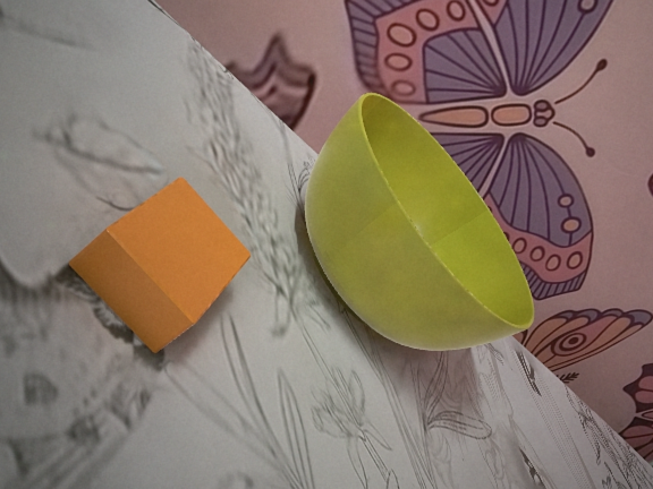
Work out which of the spot at (142, 84) and the lime green bowl near (418, 226) is closer to the camera.
the spot at (142, 84)

Estimate the camera's range to the spot at (208, 303).
18.3 centimetres

I'd like to know the distance between the lime green bowl near (418, 226) and the spot at (317, 259).
7.4 centimetres

Checking: how far is the spot at (208, 303) from the spot at (277, 405)?
4.4 centimetres

At what distance from the camera does the spot at (36, 25) appear?
22.8 centimetres

Going by depth from the camera, is the spot at (277, 405) the nearer one relative to the spot at (412, 474)?
yes

